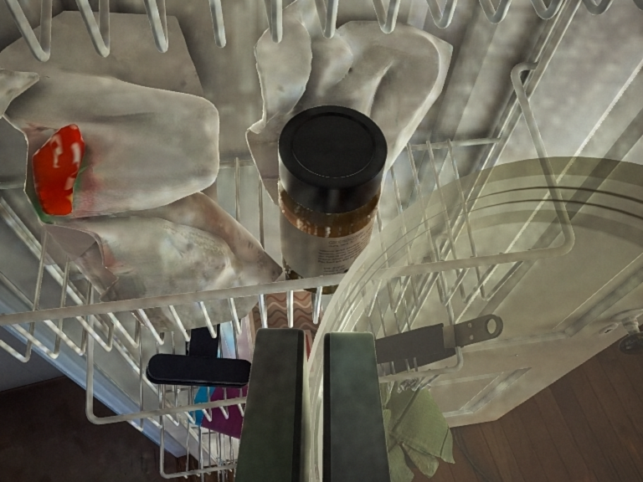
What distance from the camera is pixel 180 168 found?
222 millimetres

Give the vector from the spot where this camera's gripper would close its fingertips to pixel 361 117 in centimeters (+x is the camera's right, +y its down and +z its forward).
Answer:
(1.7, -7.3, 15.1)

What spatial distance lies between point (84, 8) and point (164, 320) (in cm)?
18.8

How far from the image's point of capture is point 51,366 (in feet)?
4.808

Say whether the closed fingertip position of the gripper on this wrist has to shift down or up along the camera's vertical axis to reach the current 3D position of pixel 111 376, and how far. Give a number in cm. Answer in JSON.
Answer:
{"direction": "down", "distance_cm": 14.5}

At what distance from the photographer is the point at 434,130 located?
0.378 meters

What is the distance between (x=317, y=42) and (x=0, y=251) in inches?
11.58

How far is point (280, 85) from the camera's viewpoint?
9.20 inches

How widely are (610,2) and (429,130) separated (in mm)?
243

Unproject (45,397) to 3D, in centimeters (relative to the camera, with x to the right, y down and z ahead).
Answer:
(-73.0, 41.6, 151.0)

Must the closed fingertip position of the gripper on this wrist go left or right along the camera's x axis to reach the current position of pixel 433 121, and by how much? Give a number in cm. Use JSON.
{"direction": "right", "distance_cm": 7.3}

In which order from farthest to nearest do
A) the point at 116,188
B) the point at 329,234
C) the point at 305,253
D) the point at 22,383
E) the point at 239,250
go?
the point at 22,383
the point at 239,250
the point at 305,253
the point at 329,234
the point at 116,188

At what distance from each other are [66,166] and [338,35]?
13.2cm

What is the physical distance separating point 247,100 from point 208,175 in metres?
0.110

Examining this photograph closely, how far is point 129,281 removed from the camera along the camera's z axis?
0.252 metres

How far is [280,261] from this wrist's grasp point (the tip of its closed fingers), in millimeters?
416

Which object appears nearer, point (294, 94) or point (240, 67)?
point (294, 94)

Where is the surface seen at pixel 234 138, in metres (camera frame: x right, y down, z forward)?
(-0.053, -0.062, 0.346)

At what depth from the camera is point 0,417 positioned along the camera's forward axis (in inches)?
58.24

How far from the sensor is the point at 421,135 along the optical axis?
0.382 metres

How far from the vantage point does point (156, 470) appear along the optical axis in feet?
4.717

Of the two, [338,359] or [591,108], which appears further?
[591,108]

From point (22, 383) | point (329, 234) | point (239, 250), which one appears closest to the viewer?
point (329, 234)

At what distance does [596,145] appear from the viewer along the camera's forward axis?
42.5cm

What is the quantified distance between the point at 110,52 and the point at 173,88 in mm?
31

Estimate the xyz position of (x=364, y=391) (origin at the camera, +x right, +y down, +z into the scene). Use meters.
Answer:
(0.005, 0.018, 0.069)
